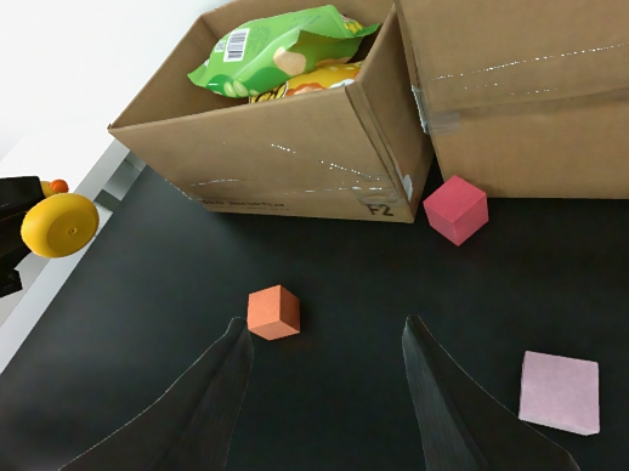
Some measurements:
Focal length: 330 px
The arm's lateral step to align the jaws with the orange cube at (276, 317) is 5.1 cm to the left.
For the fingertips to be even with the green snack bag at (299, 45), the arm must advance 24.8 cm.
Aligning the TCP with the light pink cube at (544, 397) requires a shift to the right.
Among the yellow rubber duck at (47, 233) and the pink cube at (455, 204), the end effector's fingertips are closer to the pink cube.
Along the gripper's pointing direction, the orange cube at (276, 317) lies ahead of the fingertips by 11.2 cm.
